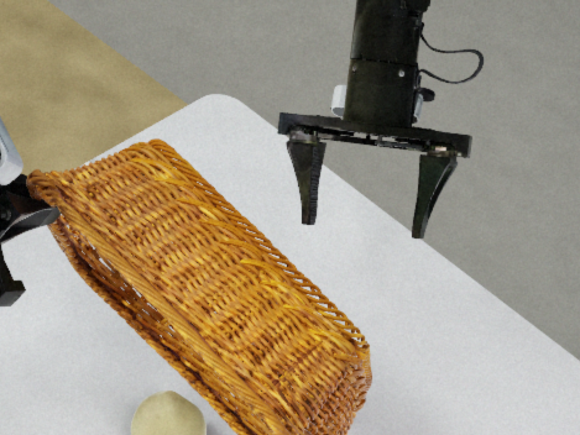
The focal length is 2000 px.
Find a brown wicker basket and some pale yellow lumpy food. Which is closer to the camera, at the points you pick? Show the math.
Brown wicker basket: at (196, 278), depth ≈ 140.4 cm
Pale yellow lumpy food: at (157, 422), depth ≈ 157.5 cm
Comparison: 140.4 < 157.5
Closer: brown wicker basket
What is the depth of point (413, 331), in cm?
177.7
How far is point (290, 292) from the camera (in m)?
1.41
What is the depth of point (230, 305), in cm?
139.7
